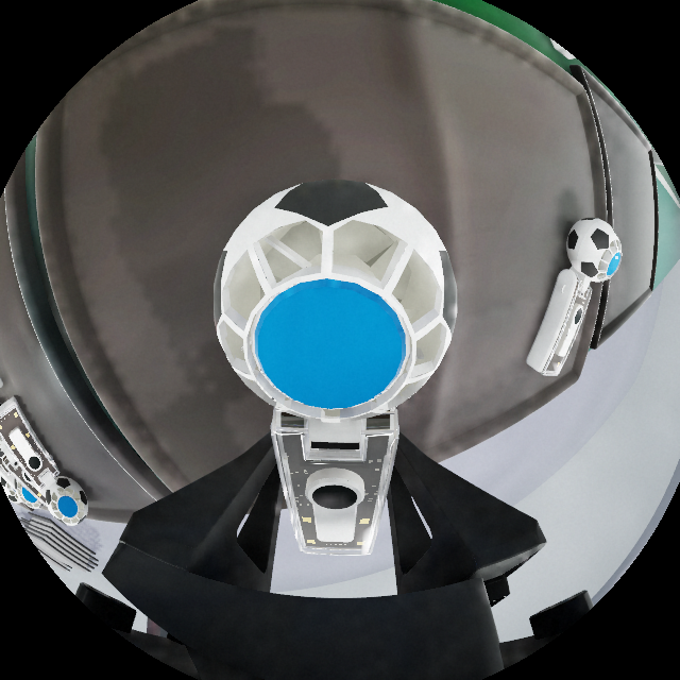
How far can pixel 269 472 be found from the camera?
0.074 metres

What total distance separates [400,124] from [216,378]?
199mm

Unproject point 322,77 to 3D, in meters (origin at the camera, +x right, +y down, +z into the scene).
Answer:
(-0.010, -0.152, 0.090)

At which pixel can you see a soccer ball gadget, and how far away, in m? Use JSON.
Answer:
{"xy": [338, 351], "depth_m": 0.045}

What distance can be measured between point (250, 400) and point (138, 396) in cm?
8.9

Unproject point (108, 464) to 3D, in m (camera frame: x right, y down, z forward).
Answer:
(-0.235, 0.127, 0.159)

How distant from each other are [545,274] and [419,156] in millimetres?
167

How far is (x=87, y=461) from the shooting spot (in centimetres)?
15.2

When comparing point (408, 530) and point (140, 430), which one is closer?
point (408, 530)

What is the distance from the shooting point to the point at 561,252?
0.176 meters

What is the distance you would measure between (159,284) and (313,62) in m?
0.163

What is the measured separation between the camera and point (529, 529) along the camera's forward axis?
0.030m

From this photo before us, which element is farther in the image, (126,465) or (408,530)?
(126,465)

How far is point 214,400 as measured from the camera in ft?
0.518

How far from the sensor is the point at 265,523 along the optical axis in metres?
0.074

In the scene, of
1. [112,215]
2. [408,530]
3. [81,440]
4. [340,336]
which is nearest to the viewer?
[340,336]

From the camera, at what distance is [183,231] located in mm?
112

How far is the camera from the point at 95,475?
0.160m
